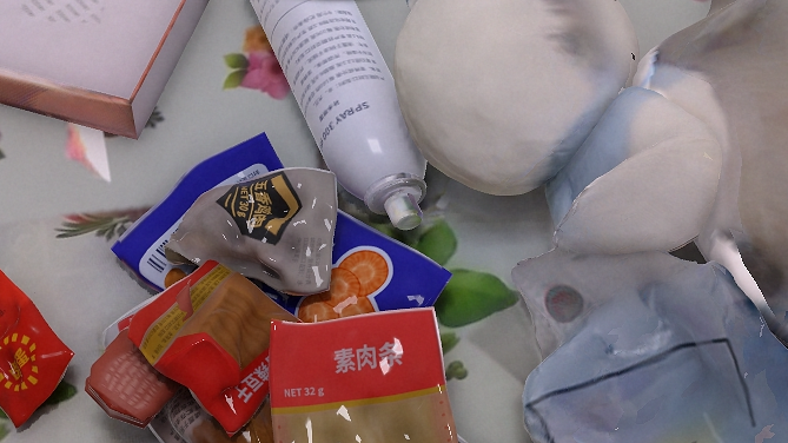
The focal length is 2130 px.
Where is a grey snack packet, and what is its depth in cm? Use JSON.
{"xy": [278, 205], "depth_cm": 108.7}
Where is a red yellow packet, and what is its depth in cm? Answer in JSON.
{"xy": [209, 365], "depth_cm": 103.1}
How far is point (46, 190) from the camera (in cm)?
117.3
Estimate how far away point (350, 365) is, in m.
1.030
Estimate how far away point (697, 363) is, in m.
1.018
